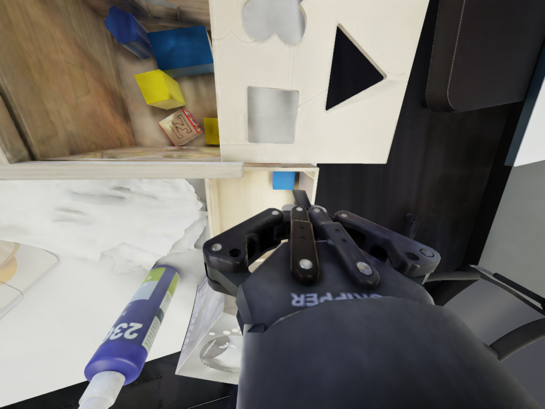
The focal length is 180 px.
### Tell me the distance from the camera to the letter cube at pixel column 184, row 127. Answer in a sentence.
Seen from the camera, the letter cube at pixel column 184, row 127 lies at a depth of 19.8 cm.

### Camera distance of the yellow block at pixel column 161, row 97? Answer in a sentence.
The yellow block at pixel column 161, row 97 lies at roughly 17.0 cm from the camera.

### How far does the letter cube at pixel column 184, row 127 sit from the yellow block at pixel column 161, row 97? Answer in a sentence.
distance from the yellow block at pixel column 161, row 97 to the letter cube at pixel column 184, row 127 is roughly 3.4 cm

### What is the depth value of the blue star block at pixel column 137, row 34? Answer in a sentence.
By my estimate, the blue star block at pixel column 137, row 34 is 15.9 cm from the camera.

### For point column 68, row 321 and point column 132, row 213, whose distance to the camera is larger? Answer in a sentence.
Comparing point column 68, row 321 with point column 132, row 213, the object at greater depth is point column 68, row 321.

### Distance of the blue spray bottle at pixel column 127, row 356 from the lens? Answer in a sentence.
In camera coordinates, the blue spray bottle at pixel column 127, row 356 has a depth of 18.2 cm.

### Which is closer to where the photo was taken from, point column 401, row 171 or point column 213, row 236? Answer in a sentence.
Of the two, point column 401, row 171 and point column 213, row 236, the one nearest the camera is point column 213, row 236.

